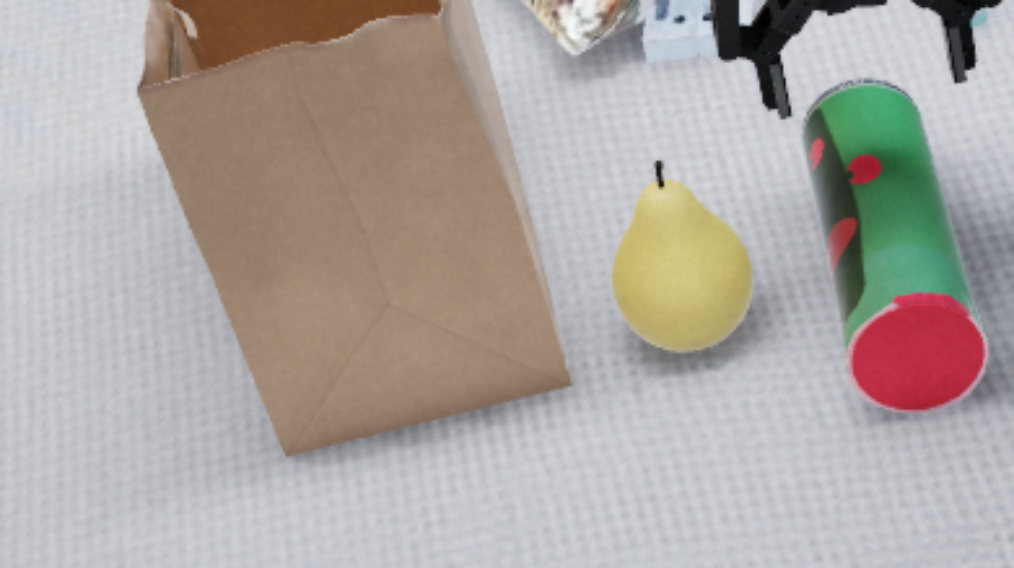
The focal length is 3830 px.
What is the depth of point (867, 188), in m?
2.00
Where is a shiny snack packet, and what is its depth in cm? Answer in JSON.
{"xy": [579, 3], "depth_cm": 227.1}
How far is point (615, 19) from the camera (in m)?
2.26
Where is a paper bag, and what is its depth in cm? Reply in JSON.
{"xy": [353, 84], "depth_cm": 190.9}
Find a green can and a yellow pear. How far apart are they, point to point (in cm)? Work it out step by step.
Green can: at (901, 322), depth ≈ 191.7 cm
Yellow pear: at (665, 260), depth ≈ 199.4 cm
Difference in the image plane ≈ 11.4 cm
Depth difference = 199.4 − 191.7 = 7.7 cm
Straight-line distance = √(difference in the image plane² + depth difference²) = √(11.4² + 7.7²) = 13.8 cm
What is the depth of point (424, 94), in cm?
191.4
